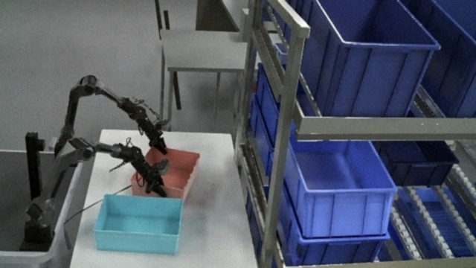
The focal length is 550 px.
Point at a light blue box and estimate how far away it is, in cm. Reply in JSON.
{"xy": [129, 217], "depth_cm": 227.8}
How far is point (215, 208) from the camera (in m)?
2.391
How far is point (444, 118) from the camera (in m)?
1.928
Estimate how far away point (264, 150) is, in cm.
249.4
